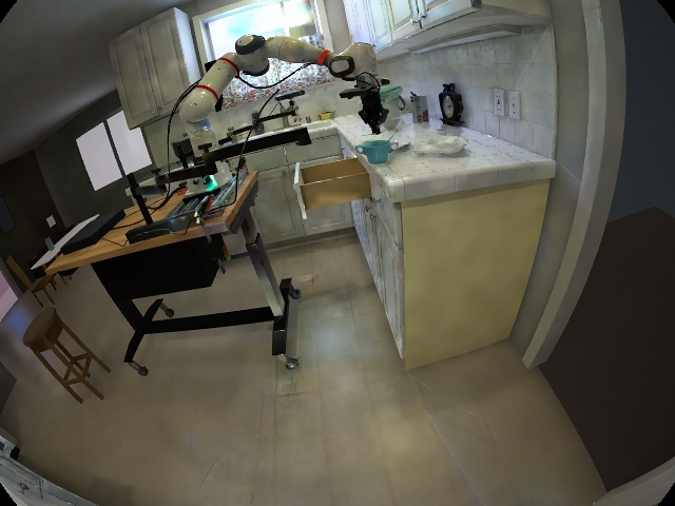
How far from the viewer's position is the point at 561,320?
879 millimetres

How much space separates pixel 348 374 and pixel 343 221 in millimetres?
1297

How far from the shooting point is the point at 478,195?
2.574 ft

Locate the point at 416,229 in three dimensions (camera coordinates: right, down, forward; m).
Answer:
(0.238, -0.072, 0.826)

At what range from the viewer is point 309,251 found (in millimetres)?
2294

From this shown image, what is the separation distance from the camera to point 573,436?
0.703m

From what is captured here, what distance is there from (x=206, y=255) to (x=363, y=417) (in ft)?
3.385

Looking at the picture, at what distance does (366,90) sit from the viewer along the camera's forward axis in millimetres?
806

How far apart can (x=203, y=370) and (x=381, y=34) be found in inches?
86.12

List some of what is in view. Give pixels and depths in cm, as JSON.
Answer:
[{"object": "cabinet door", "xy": [386, 249], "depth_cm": 105.8}, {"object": "wall cupboard door", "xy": [153, 111], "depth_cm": 178.6}, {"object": "black clock", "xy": [451, 113], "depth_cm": 129.1}, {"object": "drawer", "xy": [314, 178], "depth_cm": 137.0}]

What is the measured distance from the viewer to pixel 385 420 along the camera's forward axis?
1.047 m

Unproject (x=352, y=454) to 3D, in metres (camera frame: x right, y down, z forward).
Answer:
(0.062, 0.818, 0.936)

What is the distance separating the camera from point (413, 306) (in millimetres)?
1005

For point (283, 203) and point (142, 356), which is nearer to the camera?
point (142, 356)

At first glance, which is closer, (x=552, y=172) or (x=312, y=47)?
(x=552, y=172)

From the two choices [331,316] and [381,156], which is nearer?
[381,156]

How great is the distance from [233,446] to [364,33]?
2561 millimetres

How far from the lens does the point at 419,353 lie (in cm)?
118.1
